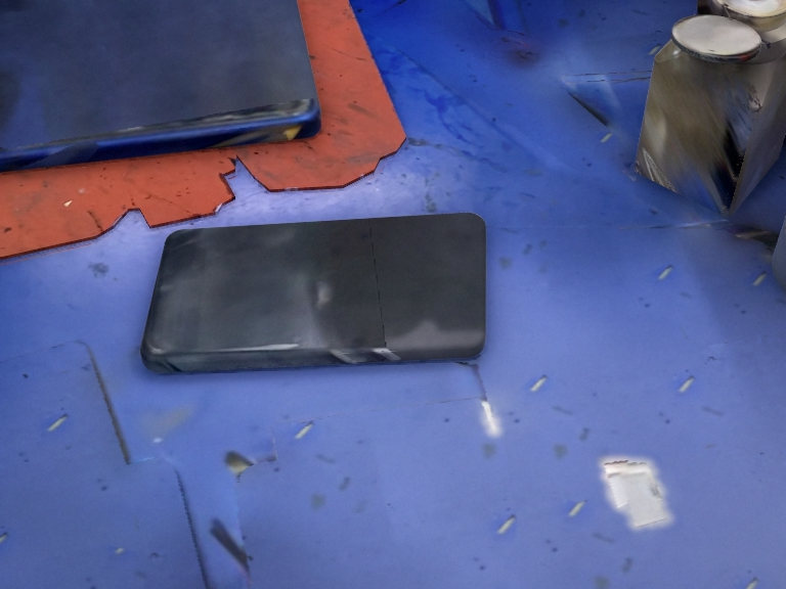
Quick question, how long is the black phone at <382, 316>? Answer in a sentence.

Measured end to end, the black phone at <382, 316> is approximately 0.138 m.

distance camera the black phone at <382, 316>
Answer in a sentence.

The black phone at <382, 316> is at a depth of 0.594 m.

